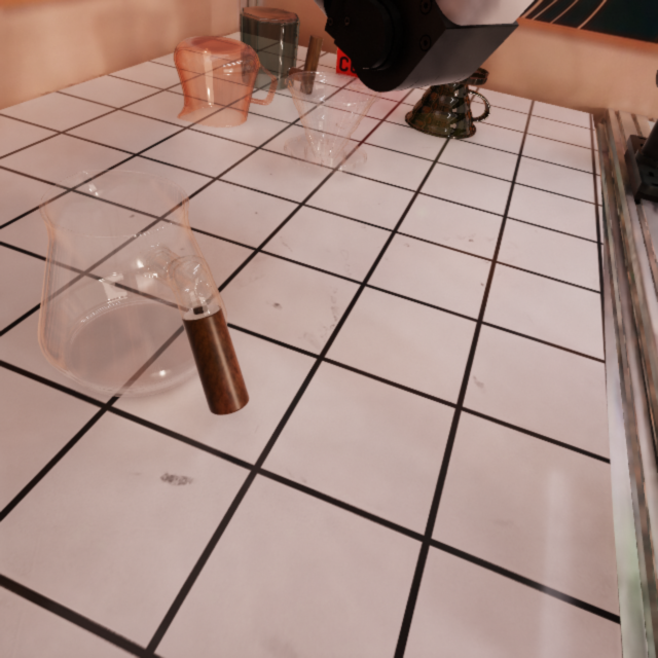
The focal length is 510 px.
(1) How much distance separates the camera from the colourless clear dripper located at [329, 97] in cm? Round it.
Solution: 60 centimetres
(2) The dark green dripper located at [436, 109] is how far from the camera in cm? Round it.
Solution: 71 centimetres
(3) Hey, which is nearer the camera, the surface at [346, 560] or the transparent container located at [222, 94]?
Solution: the surface at [346, 560]
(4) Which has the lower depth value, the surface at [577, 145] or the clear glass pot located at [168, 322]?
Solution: the clear glass pot located at [168, 322]
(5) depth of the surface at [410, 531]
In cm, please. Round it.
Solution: 27 centimetres
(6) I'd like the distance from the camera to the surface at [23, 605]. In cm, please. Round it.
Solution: 22 centimetres
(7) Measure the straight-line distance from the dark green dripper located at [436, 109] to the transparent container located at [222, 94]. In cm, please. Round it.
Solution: 30 centimetres
